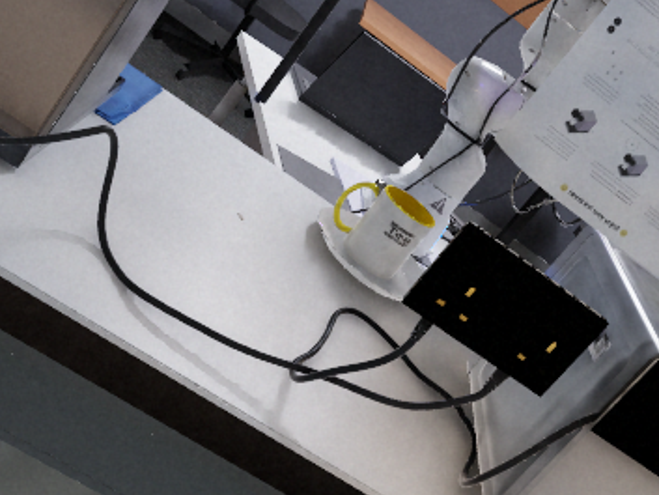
(1) In the real world, how wide is the socket at 501,284?
Solution: 0.084 m
(2) Determine the physical width of the mug.
Solution: 0.120 m
(3) Which object lies further away from the lens, the mug or the power cord at 262,357?
Solution: the mug
(4) How long is the socket at 501,284 physically?
Solution: 0.145 m
